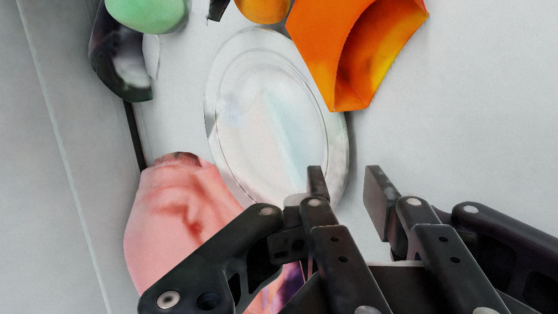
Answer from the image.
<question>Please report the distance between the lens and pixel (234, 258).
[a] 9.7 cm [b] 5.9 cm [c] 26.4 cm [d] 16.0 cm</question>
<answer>a</answer>
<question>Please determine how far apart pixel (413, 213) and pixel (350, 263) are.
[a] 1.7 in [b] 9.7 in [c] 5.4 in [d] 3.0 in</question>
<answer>a</answer>
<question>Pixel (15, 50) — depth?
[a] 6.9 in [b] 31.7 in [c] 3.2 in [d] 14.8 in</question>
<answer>d</answer>
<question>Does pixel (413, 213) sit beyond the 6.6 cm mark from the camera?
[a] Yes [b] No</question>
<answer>a</answer>
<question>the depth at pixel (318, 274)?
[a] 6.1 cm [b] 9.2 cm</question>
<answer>b</answer>
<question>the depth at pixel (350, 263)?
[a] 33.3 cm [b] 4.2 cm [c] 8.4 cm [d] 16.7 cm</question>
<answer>c</answer>
